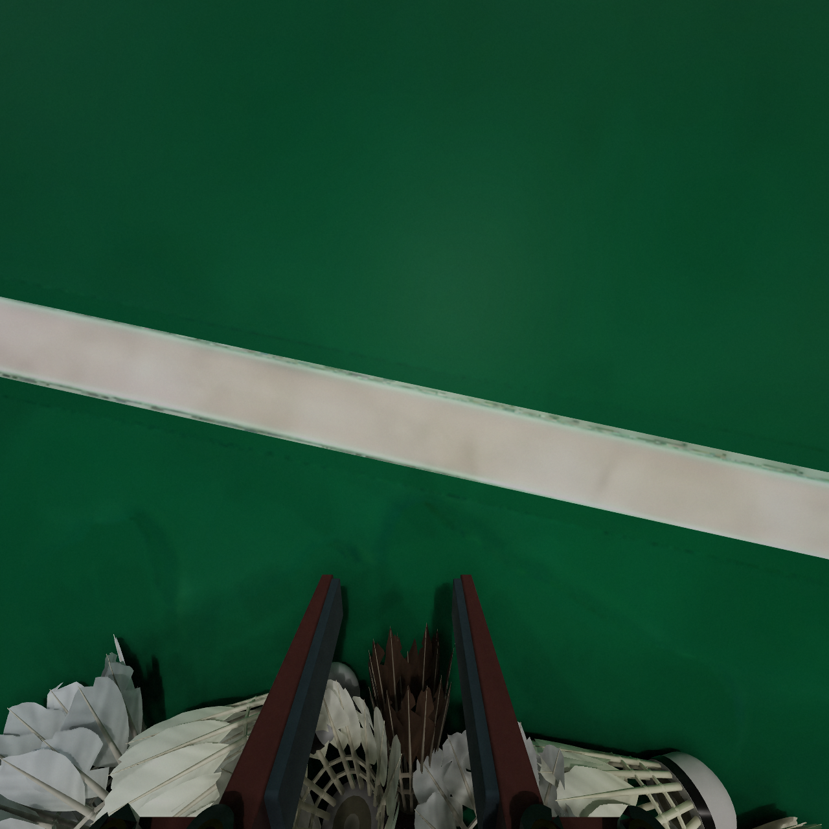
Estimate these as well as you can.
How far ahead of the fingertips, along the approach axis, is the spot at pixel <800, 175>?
11.3cm
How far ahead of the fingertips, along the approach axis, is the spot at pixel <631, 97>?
13.4cm
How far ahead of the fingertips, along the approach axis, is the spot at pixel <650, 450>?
5.2cm
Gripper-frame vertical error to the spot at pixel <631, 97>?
23.2cm up
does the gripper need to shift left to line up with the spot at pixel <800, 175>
no
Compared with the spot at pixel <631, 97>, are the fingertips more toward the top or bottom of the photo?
bottom
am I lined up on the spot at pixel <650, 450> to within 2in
no
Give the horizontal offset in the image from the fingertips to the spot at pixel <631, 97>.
13.6cm right
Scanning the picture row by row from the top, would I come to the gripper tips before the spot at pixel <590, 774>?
yes
